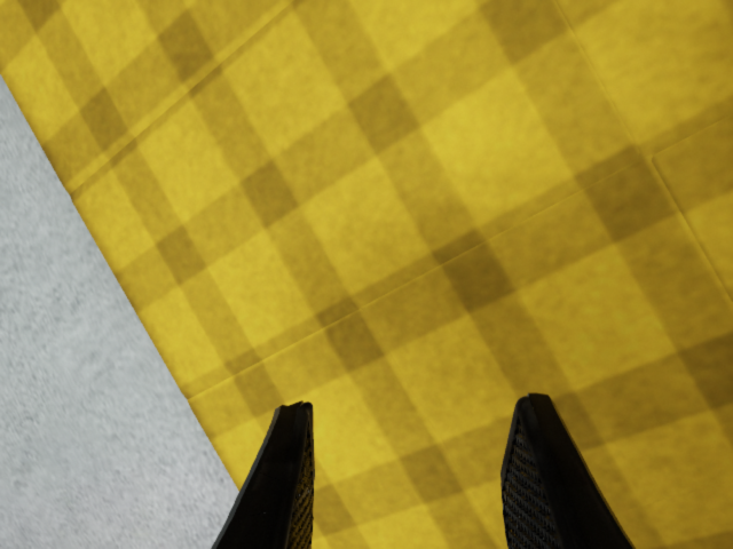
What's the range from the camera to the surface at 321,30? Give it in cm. The camera is 19.2cm from the surface at 321,30.
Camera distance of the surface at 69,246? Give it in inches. About 10.6in from the camera.
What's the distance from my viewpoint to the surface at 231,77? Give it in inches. I'd estimate 8.2in.
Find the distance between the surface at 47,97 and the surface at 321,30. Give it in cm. That's roughly 10.1cm.
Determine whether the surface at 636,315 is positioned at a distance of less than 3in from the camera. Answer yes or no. No.
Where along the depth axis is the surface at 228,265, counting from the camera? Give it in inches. Around 9.0in.
